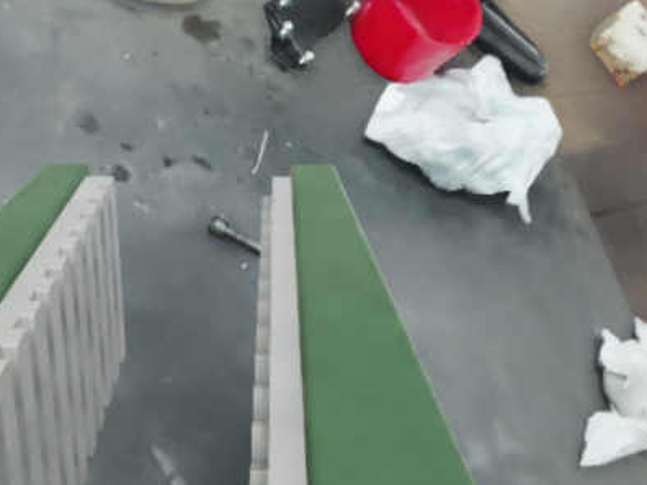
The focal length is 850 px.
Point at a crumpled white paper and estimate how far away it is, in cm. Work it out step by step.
Position in the image: (453, 141)
Opposite edges: (385, 88), (550, 156)
Span in pixels = √((550 − 385)² + (156 − 88)²) = 178 px
True span ≈ 8.3 cm
Depth = focal length × true span ÷ span in pixels = 850 × 8.3 ÷ 178 = 39.6 cm
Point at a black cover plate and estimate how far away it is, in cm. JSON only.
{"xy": [298, 15], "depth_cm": 40.0}
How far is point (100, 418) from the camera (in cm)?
8.4
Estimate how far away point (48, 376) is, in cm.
6.5
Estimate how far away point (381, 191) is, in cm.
38.4
